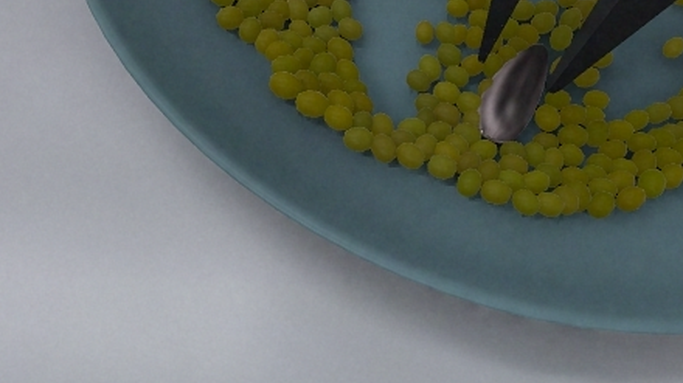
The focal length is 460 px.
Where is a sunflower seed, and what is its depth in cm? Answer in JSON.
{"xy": [511, 86], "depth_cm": 8.9}
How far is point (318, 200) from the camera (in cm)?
6.2
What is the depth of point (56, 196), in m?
0.078
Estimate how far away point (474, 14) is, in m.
0.098
